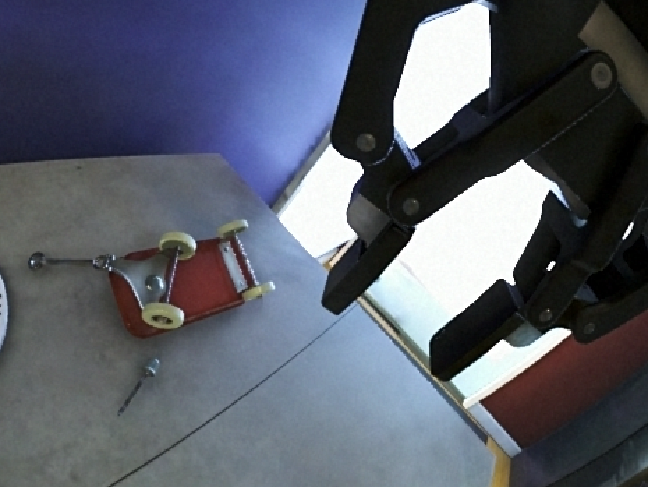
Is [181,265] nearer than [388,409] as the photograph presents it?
Yes

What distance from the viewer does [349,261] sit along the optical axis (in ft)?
0.382

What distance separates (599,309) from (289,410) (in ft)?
0.606

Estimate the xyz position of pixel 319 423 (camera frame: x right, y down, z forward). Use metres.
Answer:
(0.000, 0.118, 0.227)

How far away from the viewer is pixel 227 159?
0.490 meters

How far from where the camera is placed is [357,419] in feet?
0.820

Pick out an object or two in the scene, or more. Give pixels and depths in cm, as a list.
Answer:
- red toy cart (166, 274): 19.9 cm

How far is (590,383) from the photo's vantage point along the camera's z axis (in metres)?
1.455

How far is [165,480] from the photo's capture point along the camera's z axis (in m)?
0.142

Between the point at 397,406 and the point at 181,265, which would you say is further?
the point at 397,406

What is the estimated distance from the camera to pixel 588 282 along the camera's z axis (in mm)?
115

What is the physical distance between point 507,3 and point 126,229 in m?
0.253

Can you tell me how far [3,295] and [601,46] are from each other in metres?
0.248

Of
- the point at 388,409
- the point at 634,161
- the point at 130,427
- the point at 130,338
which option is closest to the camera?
the point at 634,161

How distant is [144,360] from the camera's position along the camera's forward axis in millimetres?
181

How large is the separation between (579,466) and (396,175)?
188.0 cm

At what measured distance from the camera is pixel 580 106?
6.7cm

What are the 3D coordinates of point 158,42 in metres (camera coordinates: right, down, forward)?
(-0.132, -0.165, 0.255)
